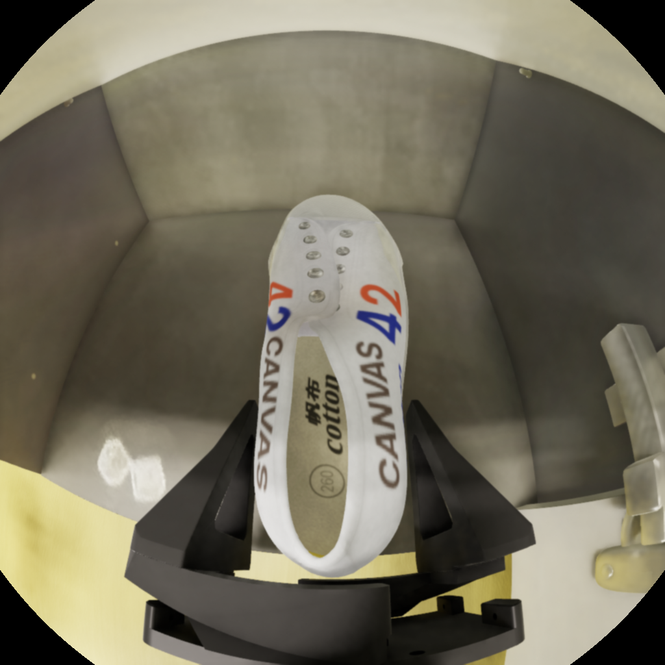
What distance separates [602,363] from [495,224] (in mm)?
151

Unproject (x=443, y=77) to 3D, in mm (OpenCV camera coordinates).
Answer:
(95, -219, 157)

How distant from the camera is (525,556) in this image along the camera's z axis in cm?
9.6

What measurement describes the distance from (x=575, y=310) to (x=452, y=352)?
0.092 m

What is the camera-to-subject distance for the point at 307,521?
10.8 cm

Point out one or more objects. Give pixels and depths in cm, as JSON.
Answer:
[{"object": "white canvas shoe", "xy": [307, 487], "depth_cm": 11.6}]

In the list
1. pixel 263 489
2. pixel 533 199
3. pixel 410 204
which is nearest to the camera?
pixel 263 489

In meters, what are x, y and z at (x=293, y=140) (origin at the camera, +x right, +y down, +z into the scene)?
(-0.037, -0.178, 0.218)

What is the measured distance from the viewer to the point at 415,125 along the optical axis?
201 mm

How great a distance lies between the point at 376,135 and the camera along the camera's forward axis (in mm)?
213

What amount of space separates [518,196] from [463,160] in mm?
93

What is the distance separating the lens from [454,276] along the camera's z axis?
23.2 cm

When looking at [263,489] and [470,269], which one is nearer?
[263,489]

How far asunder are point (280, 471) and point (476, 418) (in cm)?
14.1

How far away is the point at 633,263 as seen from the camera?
0.073 meters

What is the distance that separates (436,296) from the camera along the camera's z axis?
21.8 cm

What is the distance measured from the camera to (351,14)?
0.065 metres

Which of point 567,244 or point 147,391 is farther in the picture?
point 147,391
